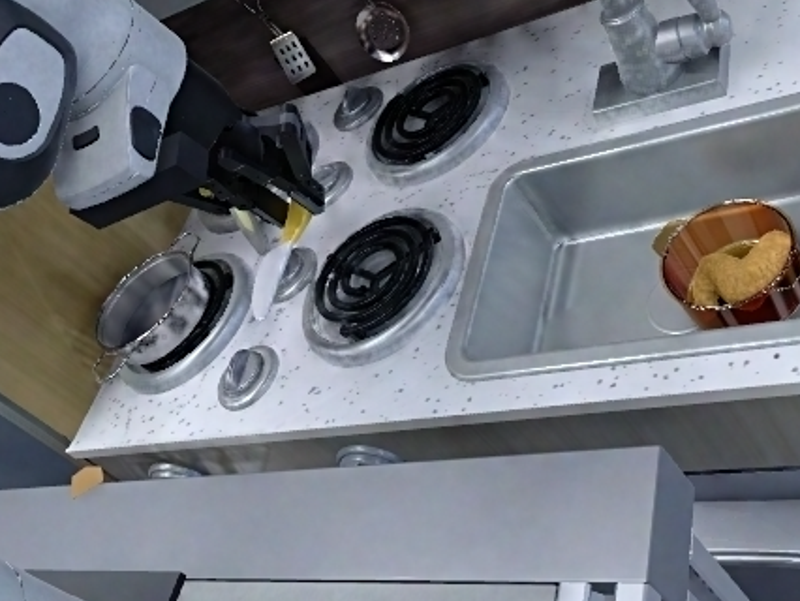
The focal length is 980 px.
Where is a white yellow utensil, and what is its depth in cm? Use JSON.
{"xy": [265, 278], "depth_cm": 70.7}
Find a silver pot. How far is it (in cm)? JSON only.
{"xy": [168, 295], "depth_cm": 81.0}
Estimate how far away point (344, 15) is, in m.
0.882
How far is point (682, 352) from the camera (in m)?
0.527
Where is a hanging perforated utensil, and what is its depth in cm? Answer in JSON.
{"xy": [385, 46], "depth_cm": 87.1}
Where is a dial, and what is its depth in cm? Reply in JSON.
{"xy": [241, 372], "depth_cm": 70.6}
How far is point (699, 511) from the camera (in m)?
0.608
